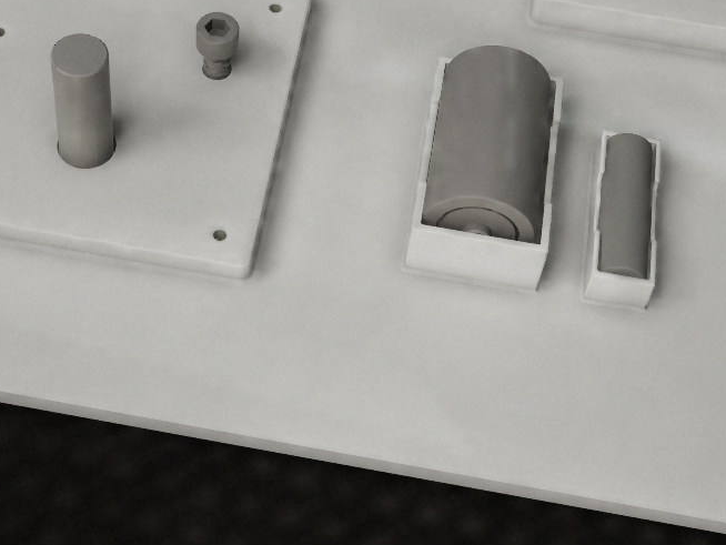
What distance separates the small gray bolt near (222, 33) from the camera?
=> ~0.489m.
What distance is the thin gray rod near (621, 149) from the camera at?
=> ~0.489m.
From this vantage point, how far off is the thick gray cylinder near (481, 113)?
=> ~0.469m.
